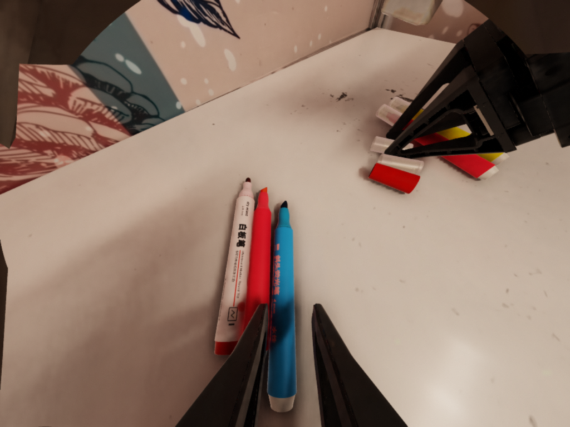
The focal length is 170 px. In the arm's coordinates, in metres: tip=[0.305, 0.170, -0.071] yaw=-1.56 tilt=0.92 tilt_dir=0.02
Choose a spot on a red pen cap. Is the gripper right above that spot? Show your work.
Red pen cap: pixel (407, 182)
Spot straight below the gripper: (289, 313)
Offset right in the picture: about 0.105 m
Offset up in the picture: about 0.100 m
Picture right, in the arm's axes = (cos(yaw), sin(yaw)) = (cos(-1.56), sin(-1.56)) = (0.011, -1.000)
Picture up, in the arm's axes = (-sin(yaw), cos(yaw)) = (1.000, 0.011)
Move = offset right * picture right + offset up * picture up = 0.105 * (0.011, -1.000) + 0.100 * (1.000, 0.011) = (0.101, -0.104) m
Goal = tip + move = (0.305, 0.170) + (0.101, -0.104) = (0.406, 0.066) m
Length of the move = sqrt(0.101^2 + (-0.104)^2) = 0.145 m
Lined up (within 0.02 m)? 0.145 >= 0.02, so no
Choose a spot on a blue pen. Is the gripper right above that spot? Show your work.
Blue pen: pixel (283, 271)
Spot straight below the gripper: (289, 313)
Offset right in the picture: about -0.004 m
Offset up in the picture: about 0.024 m
Picture right, in the arm's axes = (cos(yaw), sin(yaw)) = (cos(-1.56), sin(-1.56)) = (0.011, -1.000)
Picture up, in the arm's axes = (-sin(yaw), cos(yaw)) = (1.000, 0.011)
Move = offset right * picture right + offset up * picture up = -0.004 * (0.011, -1.000) + 0.024 * (1.000, 0.011) = (0.024, 0.004) m
Goal = tip + move = (0.305, 0.170) + (0.024, 0.004) = (0.329, 0.174) m
Length of the move = sqrt(0.024^2 + 0.004^2) = 0.024 m
Lined up (within 0.02 m)? 0.024 >= 0.02, so no
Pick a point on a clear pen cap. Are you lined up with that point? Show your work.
Clear pen cap: pixel (379, 146)
Spot straight below the gripper: (289, 313)
Offset right in the picture: about 0.097 m
Offset up in the picture: about 0.152 m
Picture right, in the arm's axes = (cos(yaw), sin(yaw)) = (cos(-1.56), sin(-1.56)) = (0.011, -1.000)
Picture up, in the arm's axes = (-sin(yaw), cos(yaw)) = (1.000, 0.011)
Move = offset right * picture right + offset up * picture up = 0.097 * (0.011, -1.000) + 0.152 * (1.000, 0.011) = (0.153, -0.095) m
Goal = tip + move = (0.305, 0.170) + (0.153, -0.095) = (0.458, 0.075) m
Length of the move = sqrt(0.153^2 + (-0.095)^2) = 0.180 m
Lined up (within 0.02 m)? 0.180 >= 0.02, so no
